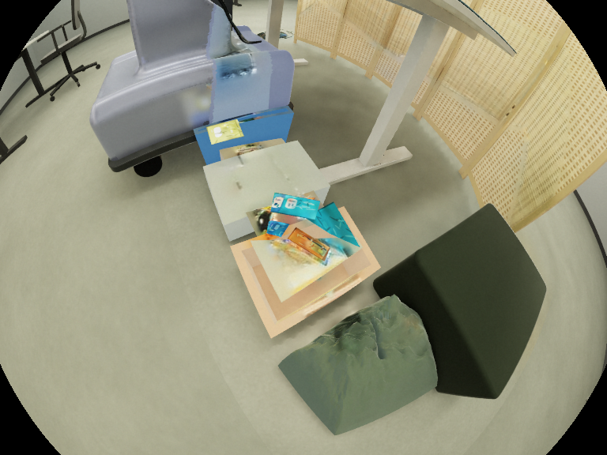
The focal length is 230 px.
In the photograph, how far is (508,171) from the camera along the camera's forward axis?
71.6cm

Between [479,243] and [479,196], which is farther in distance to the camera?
[479,196]

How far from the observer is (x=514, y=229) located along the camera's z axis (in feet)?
2.190

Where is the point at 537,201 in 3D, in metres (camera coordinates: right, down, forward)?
(0.910, -0.100, 0.553)

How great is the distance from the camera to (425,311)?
0.496 m

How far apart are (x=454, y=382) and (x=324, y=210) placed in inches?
25.06

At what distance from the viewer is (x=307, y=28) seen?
4.785 feet

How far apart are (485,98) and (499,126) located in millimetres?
165

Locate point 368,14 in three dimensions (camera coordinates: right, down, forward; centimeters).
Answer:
(45.8, -149.7, 107.0)

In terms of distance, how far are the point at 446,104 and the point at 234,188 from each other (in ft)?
4.052

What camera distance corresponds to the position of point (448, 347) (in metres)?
0.448

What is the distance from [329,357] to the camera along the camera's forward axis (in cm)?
43.4

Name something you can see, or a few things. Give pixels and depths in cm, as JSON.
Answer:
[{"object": "grey-green bin bag", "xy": [381, 334], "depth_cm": 44.8}, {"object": "pale grey box", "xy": [255, 175], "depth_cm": 69.3}, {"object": "large black box", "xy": [485, 329], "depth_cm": 40.4}, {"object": "turquoise snack pack", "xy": [312, 205], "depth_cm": 57.9}, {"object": "yellow snack pack", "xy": [213, 130], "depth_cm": 62.4}]

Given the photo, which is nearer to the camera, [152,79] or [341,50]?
[152,79]

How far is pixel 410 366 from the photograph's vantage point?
45.4cm

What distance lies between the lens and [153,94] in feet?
1.593

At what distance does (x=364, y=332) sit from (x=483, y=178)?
3.316ft

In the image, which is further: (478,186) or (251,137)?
(478,186)
